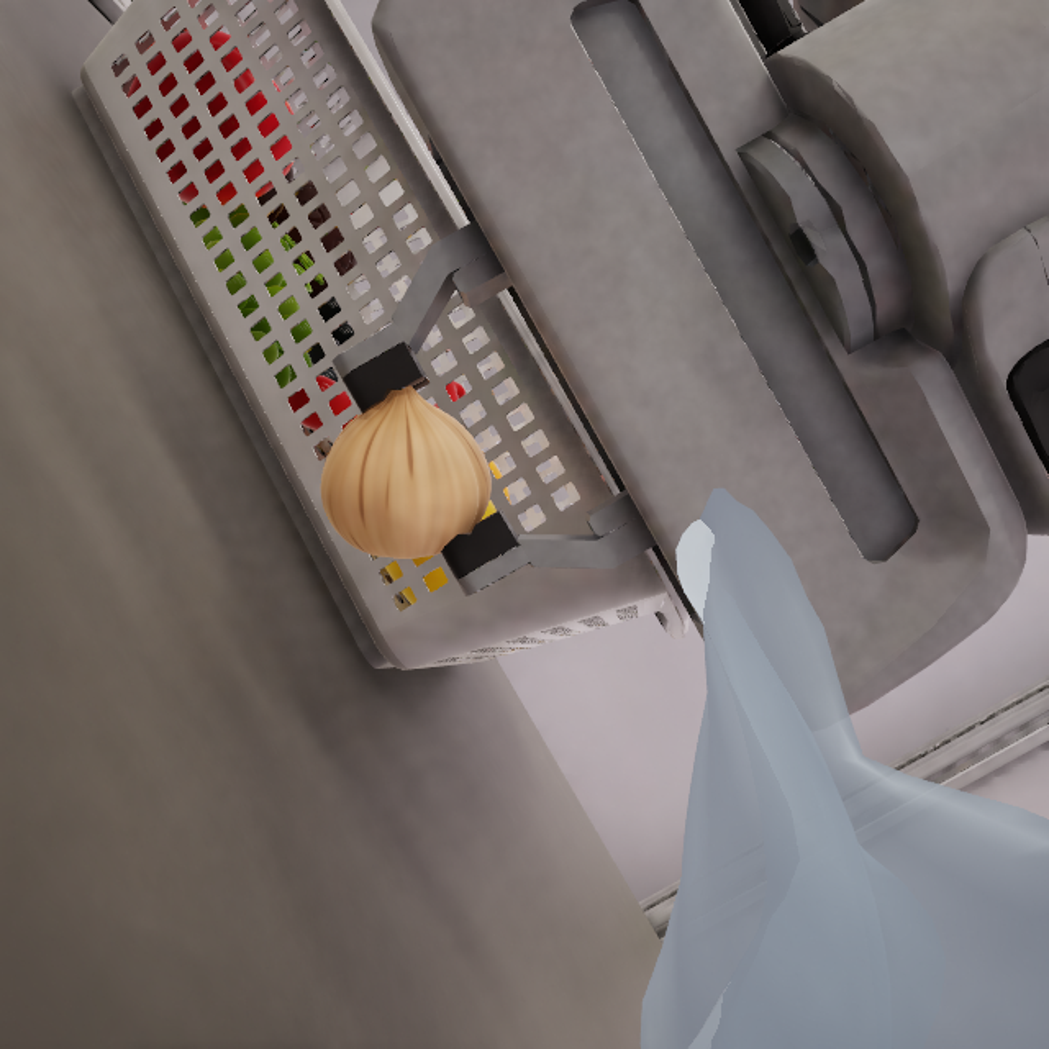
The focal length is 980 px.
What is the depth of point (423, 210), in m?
0.339
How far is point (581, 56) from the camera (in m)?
0.220
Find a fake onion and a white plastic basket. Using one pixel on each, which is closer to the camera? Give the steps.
Fake onion: pixel (405, 441), depth: about 22.6 cm
White plastic basket: pixel (520, 608), depth: about 33.3 cm
Compare the depths: 22.6 < 33.3
Closer: fake onion
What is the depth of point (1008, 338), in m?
0.205
